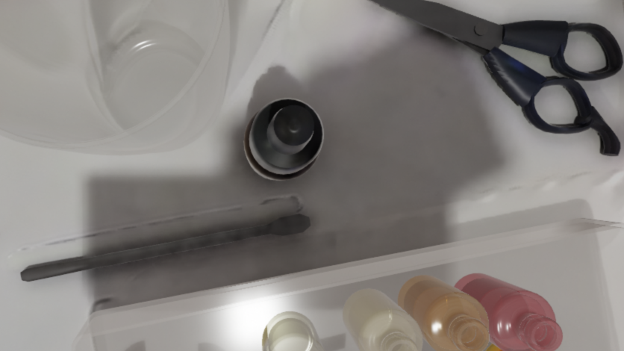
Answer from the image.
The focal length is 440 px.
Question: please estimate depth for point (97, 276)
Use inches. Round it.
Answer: 8

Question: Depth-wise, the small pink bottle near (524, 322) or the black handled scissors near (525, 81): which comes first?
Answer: small pink bottle

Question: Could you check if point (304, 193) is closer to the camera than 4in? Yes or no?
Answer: No.

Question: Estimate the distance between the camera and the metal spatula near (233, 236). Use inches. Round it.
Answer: 8

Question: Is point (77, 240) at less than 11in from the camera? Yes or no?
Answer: Yes.

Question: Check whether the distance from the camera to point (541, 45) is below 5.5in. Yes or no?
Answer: No.

